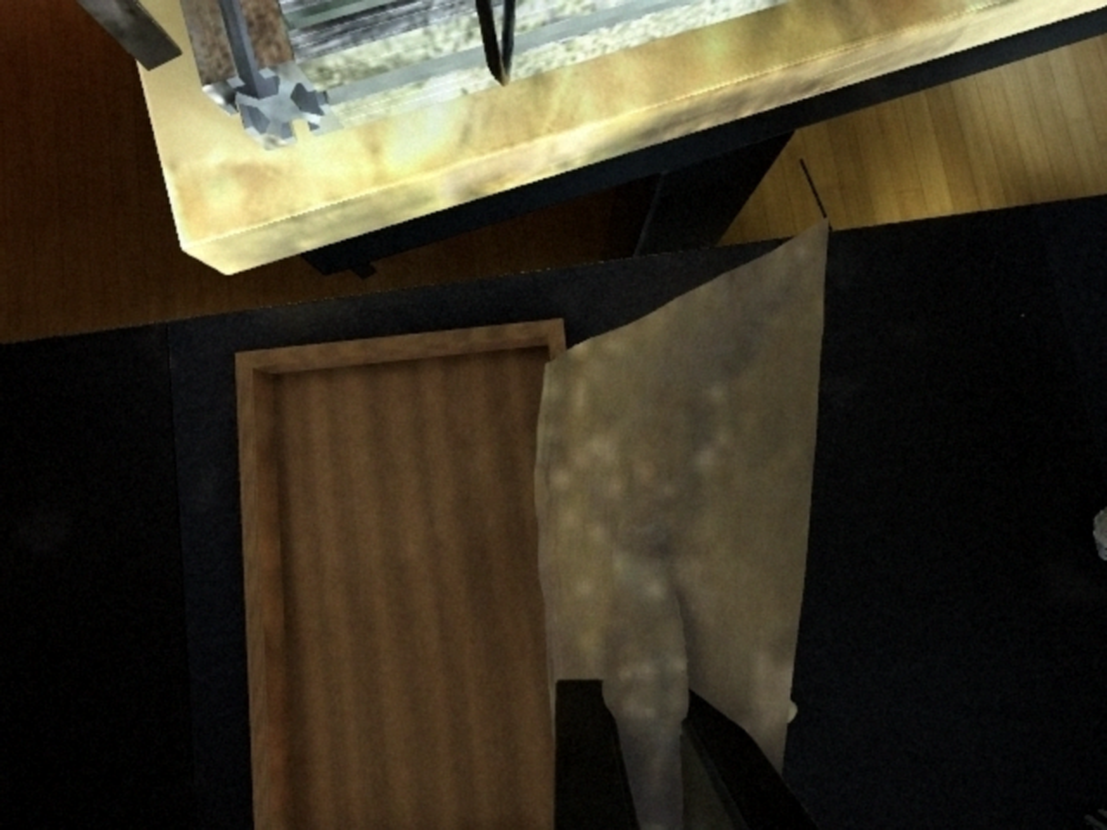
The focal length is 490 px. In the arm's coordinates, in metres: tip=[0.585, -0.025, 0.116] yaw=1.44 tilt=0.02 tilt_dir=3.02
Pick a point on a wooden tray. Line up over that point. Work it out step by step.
Wooden tray: pixel (265, 798)
Where the gripper would land: (575, 546)
Gap right in the picture ≈ -0.137 m
Gap up in the picture ≈ -0.110 m
Picture right, in the arm's axes = (cos(yaw), sin(yaw)) = (cos(1.44), sin(1.44)) = (0.130, 0.991)
Picture up, in the arm's axes = (-sin(yaw), cos(yaw)) = (-0.991, 0.130)
Move = gap right × picture right + gap up × picture up = -0.137 × (0.130, 0.991) + (-0.110) × (-0.991, 0.130) = (0.091, -0.150) m
Goal = tip + move = (0.585, -0.025) + (0.091, -0.150) = (0.676, -0.175) m
Length of the move = √(0.091² + (-0.150)²) = 0.175 m
Lined up before moving (within 0.02 m)? 0.175 ≥ 0.02, so no
